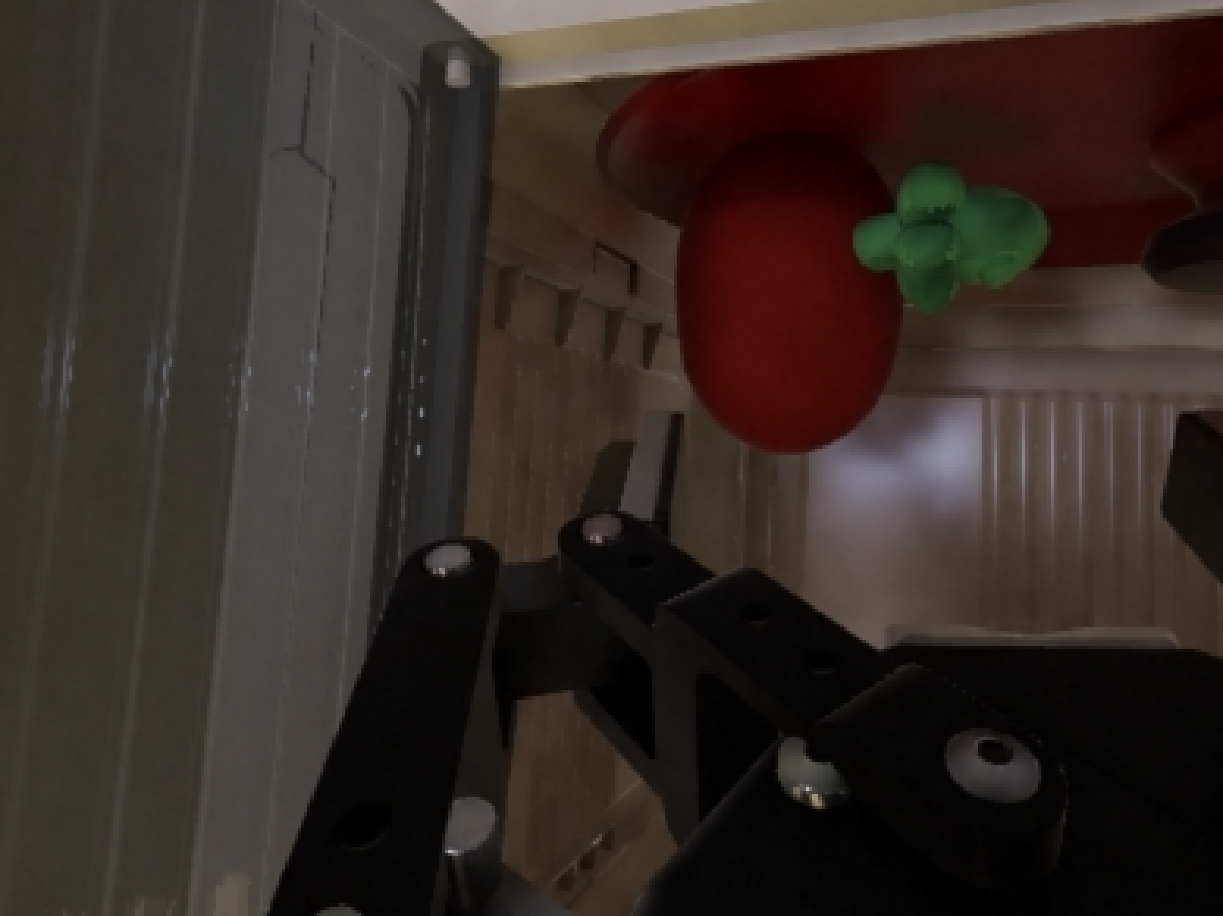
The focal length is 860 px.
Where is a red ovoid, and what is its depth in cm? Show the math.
Pixel: (763, 274)
Edges: (690, 382), (929, 160)
Size in pixels = √((929 − 690)² + (382 − 160)²) = 326 px
True size ≈ 9.7 cm
Distance from the camera = focal length × true size ÷ size in pixels = 860 × 9.7 ÷ 326 = 25.6 cm
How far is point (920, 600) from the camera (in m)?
0.376
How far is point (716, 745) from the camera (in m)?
0.094
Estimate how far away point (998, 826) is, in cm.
6.2
